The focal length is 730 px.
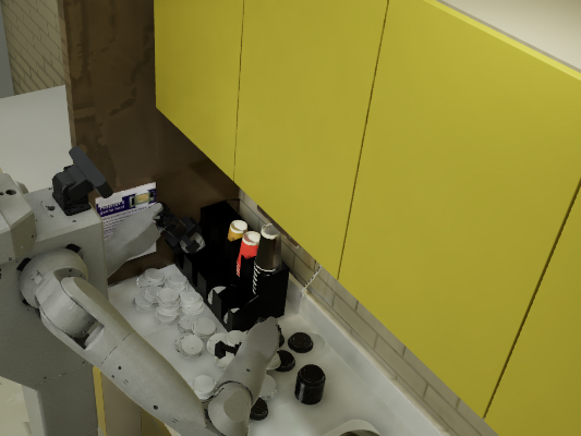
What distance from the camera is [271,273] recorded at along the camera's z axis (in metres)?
2.320

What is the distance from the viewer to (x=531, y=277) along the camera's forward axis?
3.855ft

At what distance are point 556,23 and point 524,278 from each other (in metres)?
0.402

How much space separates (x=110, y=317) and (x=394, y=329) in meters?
0.613

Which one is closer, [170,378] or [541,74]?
[541,74]

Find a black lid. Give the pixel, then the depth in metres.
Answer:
(304, 340), 2.368 metres

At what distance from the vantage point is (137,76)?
209.6 cm

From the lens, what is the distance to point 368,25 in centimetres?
131.0

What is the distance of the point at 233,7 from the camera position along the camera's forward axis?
1.659m

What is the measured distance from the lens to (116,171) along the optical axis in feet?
7.348

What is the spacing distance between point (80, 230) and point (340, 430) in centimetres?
97.1

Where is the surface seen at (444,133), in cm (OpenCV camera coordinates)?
(25.9, -14.2, 123.7)

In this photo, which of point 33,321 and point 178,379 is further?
point 33,321

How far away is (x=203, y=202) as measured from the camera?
2.539 metres

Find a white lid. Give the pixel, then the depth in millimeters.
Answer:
(190,347), 2289 millimeters

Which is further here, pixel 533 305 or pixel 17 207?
pixel 17 207

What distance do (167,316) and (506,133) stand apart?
60.39 inches

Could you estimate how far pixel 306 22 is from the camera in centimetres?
145.5

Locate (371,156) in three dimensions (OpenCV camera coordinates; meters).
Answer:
(0.156, -0.119, 1.415)
